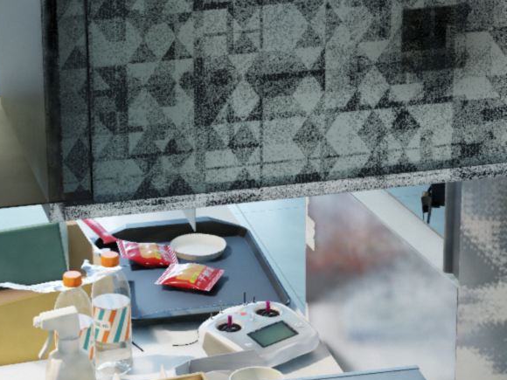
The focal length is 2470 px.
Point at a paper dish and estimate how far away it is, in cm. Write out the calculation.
Pixel: (197, 244)
Endpoints: (170, 247), (225, 247)
Apparent size = 225 - 170 = 55 px
Physical size ≈ 10.1 cm
Distance from the camera = focal length · physical size / apparent size = 2470 · 10.1 / 55 = 453.6 cm
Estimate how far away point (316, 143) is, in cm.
281.2
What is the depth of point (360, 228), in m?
3.98
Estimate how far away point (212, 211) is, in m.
4.78
